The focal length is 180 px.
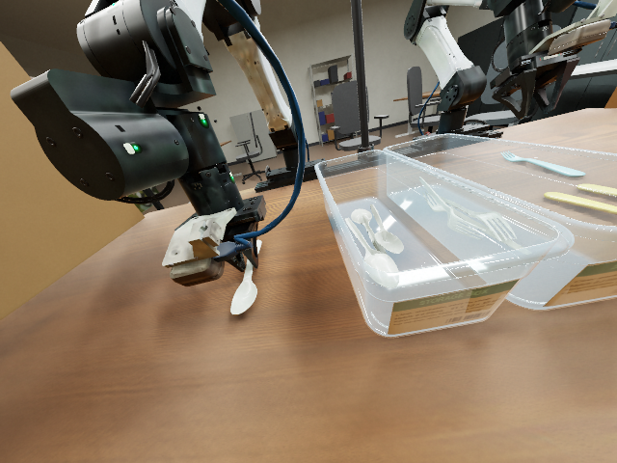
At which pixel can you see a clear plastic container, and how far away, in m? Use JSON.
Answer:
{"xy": [474, 255], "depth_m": 0.176}

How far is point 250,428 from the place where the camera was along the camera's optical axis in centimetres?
13.9

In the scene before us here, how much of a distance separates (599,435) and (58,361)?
499mm

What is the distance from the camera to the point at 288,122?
46.5 centimetres

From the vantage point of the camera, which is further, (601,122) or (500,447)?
(601,122)

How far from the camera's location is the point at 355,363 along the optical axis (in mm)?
159

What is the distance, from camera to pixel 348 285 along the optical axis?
228 millimetres

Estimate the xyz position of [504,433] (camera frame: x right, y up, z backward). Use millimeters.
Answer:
(124, -127, -113)

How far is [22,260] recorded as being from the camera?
35.3 cm

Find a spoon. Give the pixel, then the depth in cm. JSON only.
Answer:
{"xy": [242, 299], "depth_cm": 23.9}

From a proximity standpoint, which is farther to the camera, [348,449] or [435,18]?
[435,18]

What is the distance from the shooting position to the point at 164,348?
208 millimetres

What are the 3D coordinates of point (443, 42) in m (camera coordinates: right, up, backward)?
(0.373, 0.518, -0.493)

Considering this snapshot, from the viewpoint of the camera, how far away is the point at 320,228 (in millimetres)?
349

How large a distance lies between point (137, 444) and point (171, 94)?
28.8 cm

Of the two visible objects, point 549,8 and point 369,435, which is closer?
point 369,435

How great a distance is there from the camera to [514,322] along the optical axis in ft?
0.524

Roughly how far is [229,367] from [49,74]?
23.9 centimetres
